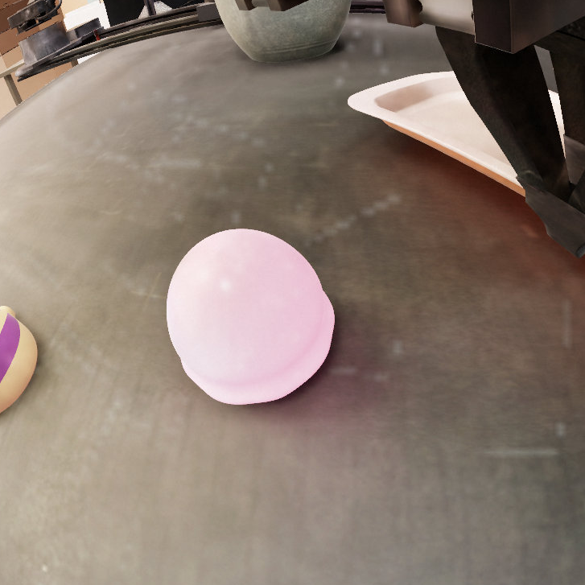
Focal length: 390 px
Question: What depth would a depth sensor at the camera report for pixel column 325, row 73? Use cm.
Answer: Roughly 25.3 centimetres.

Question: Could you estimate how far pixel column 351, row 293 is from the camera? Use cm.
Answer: I'd estimate 12.1 centimetres.

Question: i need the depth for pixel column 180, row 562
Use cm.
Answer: I'd estimate 7.6 centimetres.

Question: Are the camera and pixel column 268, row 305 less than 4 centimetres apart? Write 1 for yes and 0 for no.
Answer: 0

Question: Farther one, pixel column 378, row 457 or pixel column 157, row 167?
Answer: Pixel column 157, row 167 sits farther back.

